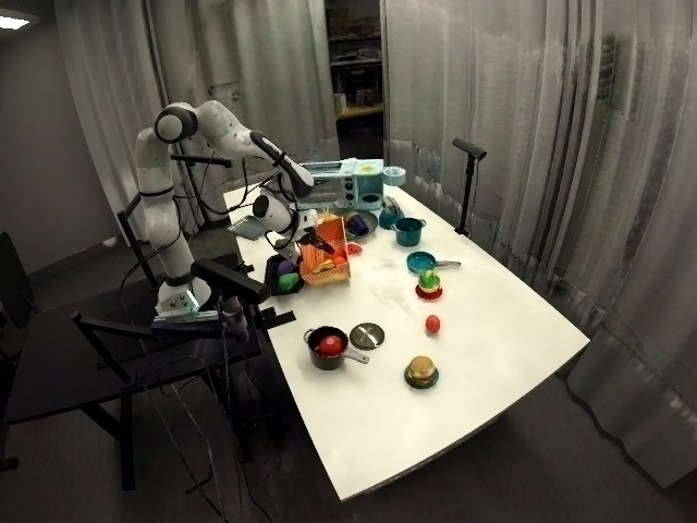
Q: For this image, determine the depth of the teal pot at pixel (403,227). Measure in centimetres.
A: ~145.7 centimeters
Q: What's the camera depth reading for the black saucepan at pixel (333,363) in centimetres?
A: ~92.5 centimeters
Q: Please report the distance between the lens and the round pot lid at pixel (358,339). Measure in centimetres.
A: ~103.5 centimeters
Q: For the log: distance between point (143,291) and the teal pot at pixel (403,227) in centimetres?
A: ~119.1 centimeters
Q: Is it the teal frying pan at pixel (415,260) or point (224,154) that's closer to the camera?
A: point (224,154)
Q: What distance separates point (533,437) from the camera in centimetres?
A: ~136.7 centimeters
